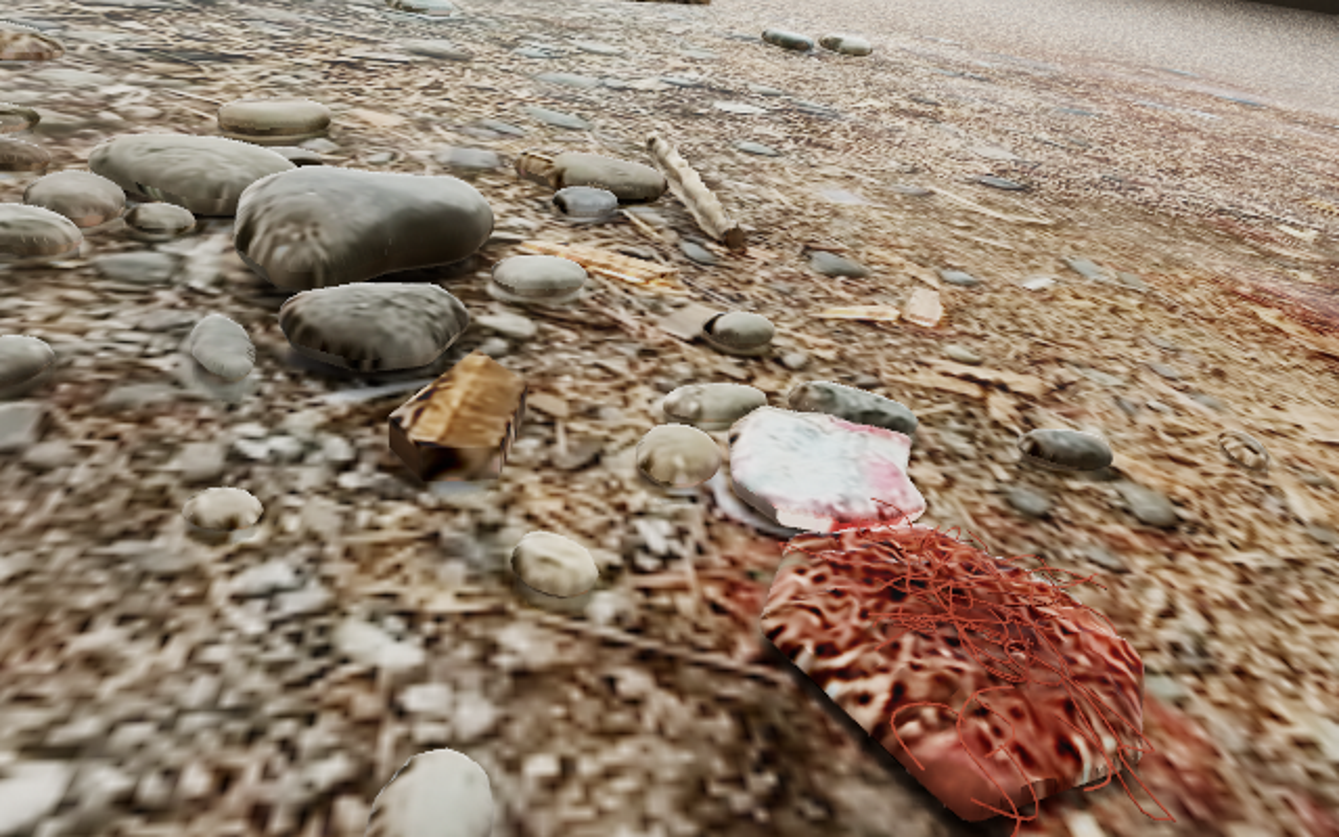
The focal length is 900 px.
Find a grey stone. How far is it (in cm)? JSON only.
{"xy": [319, 327], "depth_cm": 34.6}
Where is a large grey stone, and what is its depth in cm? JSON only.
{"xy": [308, 204], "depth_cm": 39.4}
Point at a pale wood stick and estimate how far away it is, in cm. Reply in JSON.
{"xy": [693, 191], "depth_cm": 60.0}
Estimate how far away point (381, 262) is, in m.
0.411
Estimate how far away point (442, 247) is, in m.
0.432
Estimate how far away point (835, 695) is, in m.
0.242
